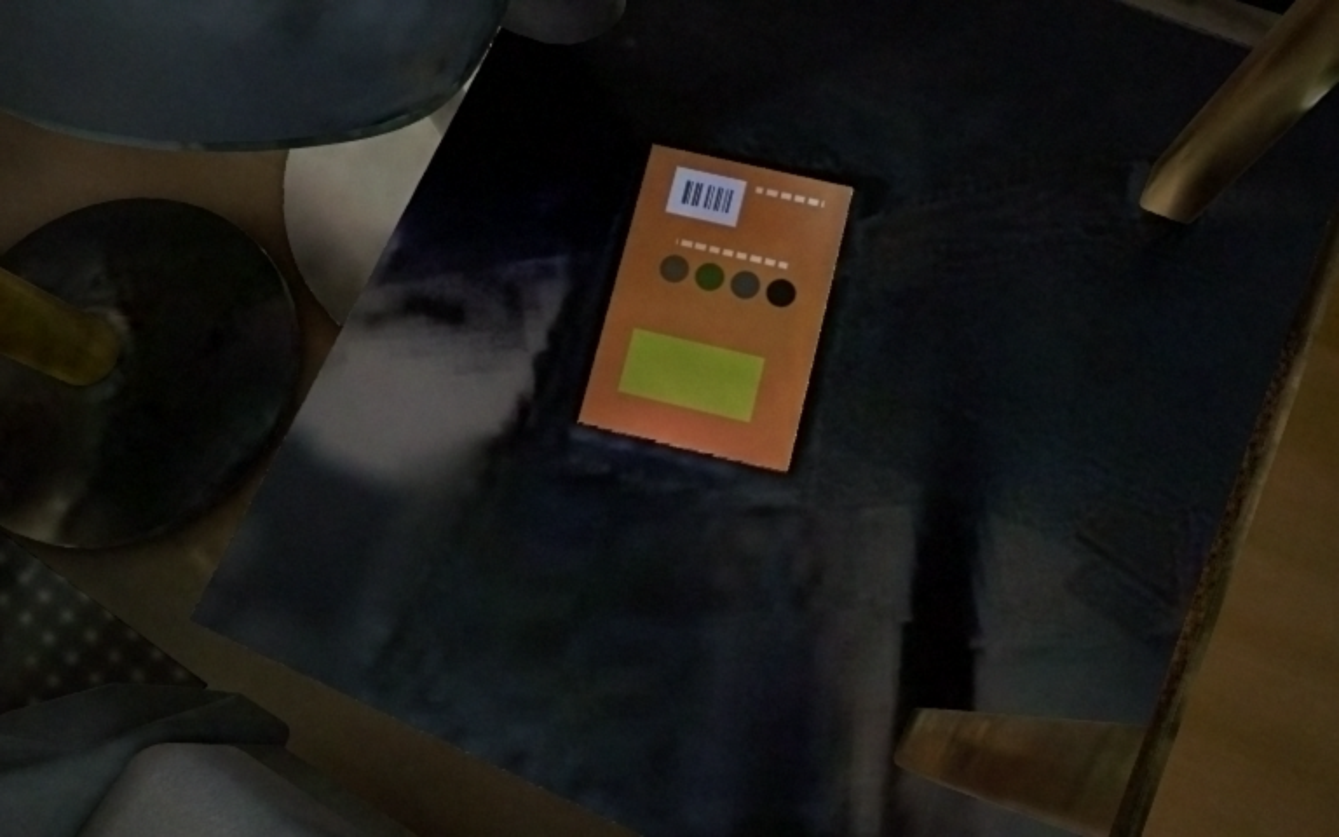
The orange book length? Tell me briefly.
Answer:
My estimate is 19.0cm.
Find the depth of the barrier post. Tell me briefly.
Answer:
I'd estimate 124.1cm.
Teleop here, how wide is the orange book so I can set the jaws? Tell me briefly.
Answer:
Approximately 13.3cm.
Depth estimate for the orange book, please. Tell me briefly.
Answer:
Around 85.0cm.
